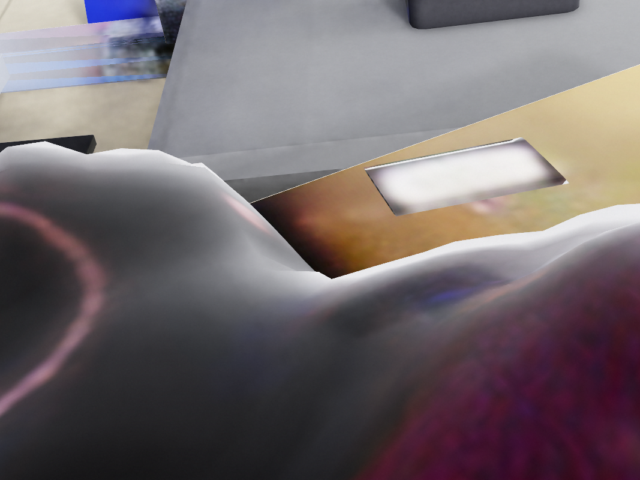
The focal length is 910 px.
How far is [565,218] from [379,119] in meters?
0.289

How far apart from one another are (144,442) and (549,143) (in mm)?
375

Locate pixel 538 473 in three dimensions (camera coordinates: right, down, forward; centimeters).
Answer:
(5.0, 5.4, 20.9)

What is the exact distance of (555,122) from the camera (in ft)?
1.925

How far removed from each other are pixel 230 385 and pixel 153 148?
52.4cm

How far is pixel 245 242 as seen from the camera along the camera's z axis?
423mm

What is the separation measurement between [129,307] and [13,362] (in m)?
0.048

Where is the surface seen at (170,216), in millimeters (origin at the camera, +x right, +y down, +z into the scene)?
(-72, -11, 436)

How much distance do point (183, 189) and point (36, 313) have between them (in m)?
0.119

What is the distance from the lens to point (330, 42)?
89.2cm

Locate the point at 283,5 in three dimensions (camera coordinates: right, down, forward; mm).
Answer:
(-39, -252, 971)

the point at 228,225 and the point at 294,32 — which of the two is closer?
the point at 228,225

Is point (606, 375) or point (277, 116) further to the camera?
point (277, 116)

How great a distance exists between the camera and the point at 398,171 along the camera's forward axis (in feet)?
1.003

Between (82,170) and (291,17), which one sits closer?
(82,170)

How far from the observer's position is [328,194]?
0.557 meters

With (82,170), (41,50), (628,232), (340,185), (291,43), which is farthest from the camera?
(41,50)

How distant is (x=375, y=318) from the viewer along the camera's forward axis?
12.19 inches

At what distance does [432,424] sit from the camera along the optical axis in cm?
22.7

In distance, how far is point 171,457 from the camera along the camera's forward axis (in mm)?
268

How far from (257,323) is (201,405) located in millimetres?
56

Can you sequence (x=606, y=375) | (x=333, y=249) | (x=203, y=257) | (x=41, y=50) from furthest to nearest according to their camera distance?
(x=41, y=50)
(x=333, y=249)
(x=203, y=257)
(x=606, y=375)

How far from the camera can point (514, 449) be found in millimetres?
215
